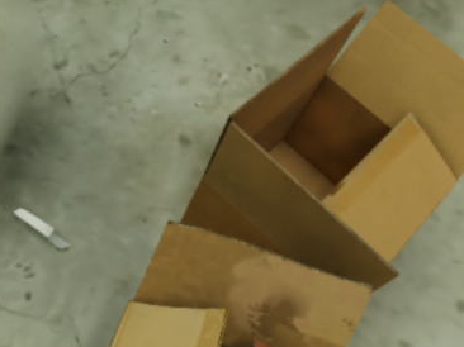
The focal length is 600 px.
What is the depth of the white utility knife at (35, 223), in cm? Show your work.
Physical size ≈ 11.3 cm
Opposite edges: (16, 210), (67, 246)
Size in pixels = √((67 - 16)² + (246 - 210)²) = 62 px
Depth = focal length · physical size / size in pixels = 600 · 11.3 / 62 = 109.4 cm
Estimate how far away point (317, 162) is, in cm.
121.1
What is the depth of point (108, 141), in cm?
117.3
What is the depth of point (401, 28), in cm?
99.5
